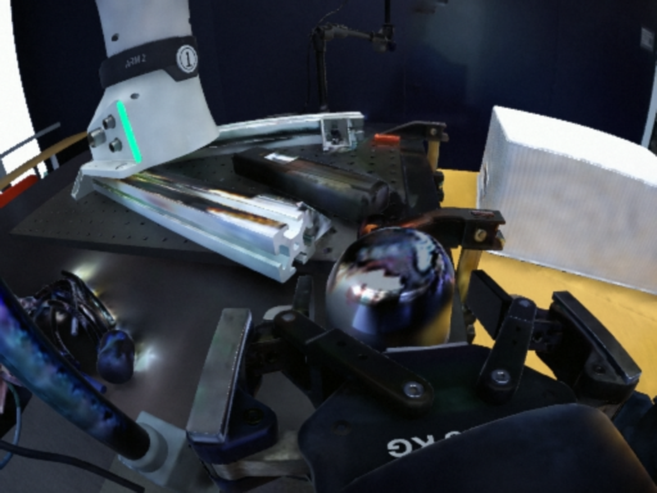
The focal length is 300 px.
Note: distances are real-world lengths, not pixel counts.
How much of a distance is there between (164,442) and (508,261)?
0.413 metres

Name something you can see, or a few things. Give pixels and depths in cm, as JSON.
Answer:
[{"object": "black block", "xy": [315, 181], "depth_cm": 26.3}]

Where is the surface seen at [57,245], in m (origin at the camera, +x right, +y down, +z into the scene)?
(-0.352, -0.001, 0.285)

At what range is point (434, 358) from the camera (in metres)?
0.089

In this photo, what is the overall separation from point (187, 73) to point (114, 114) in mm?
98

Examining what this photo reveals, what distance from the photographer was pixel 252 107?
1.821m

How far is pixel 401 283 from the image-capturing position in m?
0.128

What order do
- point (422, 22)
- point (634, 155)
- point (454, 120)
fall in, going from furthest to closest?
point (454, 120) → point (422, 22) → point (634, 155)

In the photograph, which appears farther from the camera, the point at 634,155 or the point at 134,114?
the point at 634,155

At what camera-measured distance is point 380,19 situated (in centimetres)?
141.1

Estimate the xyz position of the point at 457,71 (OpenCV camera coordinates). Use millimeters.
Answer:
(785, -1066, 1530)

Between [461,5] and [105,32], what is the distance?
1.880 meters

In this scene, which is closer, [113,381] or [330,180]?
[113,381]

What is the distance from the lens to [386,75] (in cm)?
161.5

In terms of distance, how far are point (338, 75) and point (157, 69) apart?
1.653 metres

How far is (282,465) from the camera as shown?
63mm

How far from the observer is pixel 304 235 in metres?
0.219

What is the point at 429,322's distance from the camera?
12.7 cm
